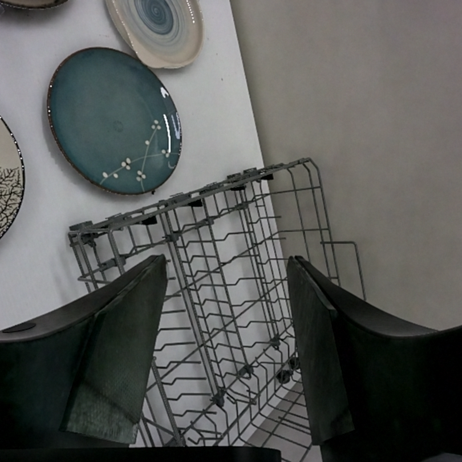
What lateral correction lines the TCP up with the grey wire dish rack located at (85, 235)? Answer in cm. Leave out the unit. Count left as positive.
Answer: 19.9
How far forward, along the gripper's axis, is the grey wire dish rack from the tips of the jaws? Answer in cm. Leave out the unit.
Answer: 19.6
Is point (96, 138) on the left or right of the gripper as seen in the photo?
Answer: left
